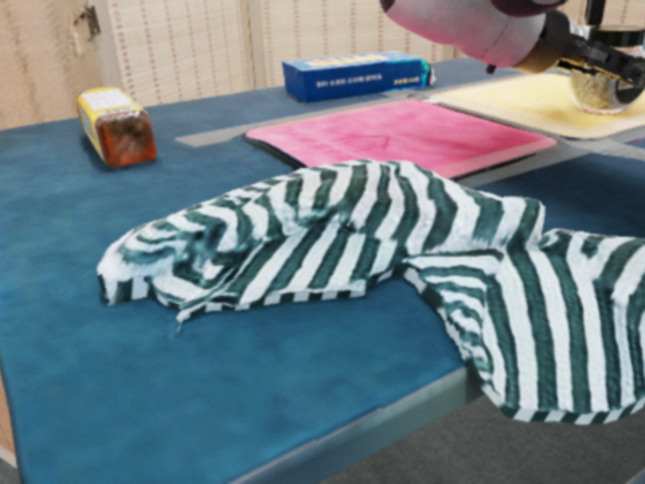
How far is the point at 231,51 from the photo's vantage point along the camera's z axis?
1226 mm

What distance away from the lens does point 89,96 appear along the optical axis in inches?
26.31

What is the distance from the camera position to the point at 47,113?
90.6 centimetres

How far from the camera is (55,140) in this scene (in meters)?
0.713

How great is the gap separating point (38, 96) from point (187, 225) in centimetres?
67.3

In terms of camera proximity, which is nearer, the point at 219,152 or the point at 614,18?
the point at 219,152

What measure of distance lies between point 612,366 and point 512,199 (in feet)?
0.400

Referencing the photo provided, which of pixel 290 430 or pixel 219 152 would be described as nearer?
pixel 290 430

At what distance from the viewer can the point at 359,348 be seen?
0.310 meters

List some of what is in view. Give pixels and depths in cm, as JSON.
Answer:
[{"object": "yellow mat", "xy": [550, 101], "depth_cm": 76.6}]

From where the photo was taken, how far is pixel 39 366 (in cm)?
31.0

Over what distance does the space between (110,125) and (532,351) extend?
478mm

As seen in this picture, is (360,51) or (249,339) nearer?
(249,339)

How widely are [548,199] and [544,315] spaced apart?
200mm

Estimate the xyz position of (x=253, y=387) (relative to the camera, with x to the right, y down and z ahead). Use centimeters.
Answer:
(-3.6, 7.6, 28.6)

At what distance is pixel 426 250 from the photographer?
376 millimetres

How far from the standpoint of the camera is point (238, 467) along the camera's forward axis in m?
0.242

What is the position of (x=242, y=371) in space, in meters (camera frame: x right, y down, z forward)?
(-0.044, 0.071, 0.298)
